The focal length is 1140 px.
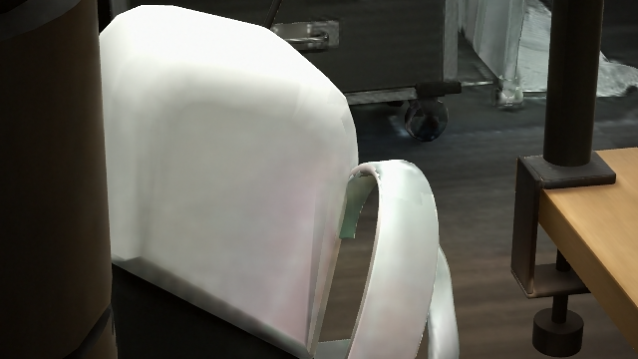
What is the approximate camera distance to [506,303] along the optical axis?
78.31 inches

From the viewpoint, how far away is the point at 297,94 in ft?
1.022

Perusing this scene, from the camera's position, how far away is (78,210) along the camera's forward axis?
14.6 centimetres

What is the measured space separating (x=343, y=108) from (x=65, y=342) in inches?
7.00

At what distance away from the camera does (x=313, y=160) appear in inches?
12.57

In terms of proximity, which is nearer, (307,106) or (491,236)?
(307,106)

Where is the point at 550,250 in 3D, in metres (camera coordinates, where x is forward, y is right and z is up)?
(2.159, 0.438, -0.135)

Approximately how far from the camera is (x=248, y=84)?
0.308m

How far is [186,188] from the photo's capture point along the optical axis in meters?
0.317

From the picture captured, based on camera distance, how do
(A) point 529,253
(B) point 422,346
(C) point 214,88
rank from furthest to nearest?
(B) point 422,346 > (A) point 529,253 > (C) point 214,88

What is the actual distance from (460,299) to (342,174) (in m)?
1.712

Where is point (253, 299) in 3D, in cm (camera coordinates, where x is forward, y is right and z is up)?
(33.5, -1.9, -3.5)

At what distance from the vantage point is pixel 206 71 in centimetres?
30.5

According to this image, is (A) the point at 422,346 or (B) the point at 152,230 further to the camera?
(A) the point at 422,346

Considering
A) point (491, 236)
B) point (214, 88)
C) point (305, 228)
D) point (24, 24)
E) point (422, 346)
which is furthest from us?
point (491, 236)

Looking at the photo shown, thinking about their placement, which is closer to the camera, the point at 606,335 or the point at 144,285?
the point at 144,285

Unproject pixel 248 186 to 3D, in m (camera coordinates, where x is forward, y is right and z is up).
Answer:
(0.320, -0.020, -0.002)

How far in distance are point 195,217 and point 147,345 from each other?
0.154ft

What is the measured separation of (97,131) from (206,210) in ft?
0.567

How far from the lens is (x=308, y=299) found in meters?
0.337

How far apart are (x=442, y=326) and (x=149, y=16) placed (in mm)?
149

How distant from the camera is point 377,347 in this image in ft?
1.037

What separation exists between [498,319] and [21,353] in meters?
1.844
